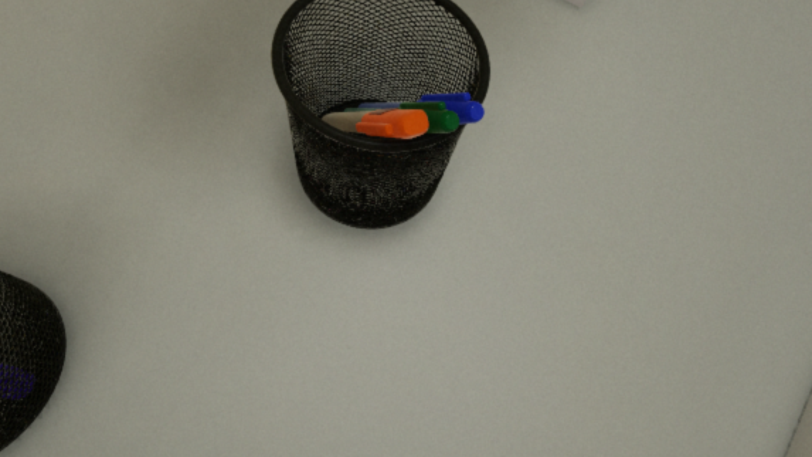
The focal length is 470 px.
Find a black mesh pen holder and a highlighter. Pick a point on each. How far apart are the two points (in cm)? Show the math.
Black mesh pen holder: pixel (386, 183), depth: about 21.0 cm
Highlighter: pixel (417, 122), depth: about 16.1 cm
Difference in the image plane: about 2.4 cm
Depth difference = 21.0 - 16.1 = 4.9 cm
Straight-line distance = sqrt(difference in the image plane^2 + depth difference^2) = sqrt(2.4^2 + 4.9^2) = 5.5 cm
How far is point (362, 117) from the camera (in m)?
0.201
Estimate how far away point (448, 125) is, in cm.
16.1
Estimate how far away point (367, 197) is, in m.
0.222
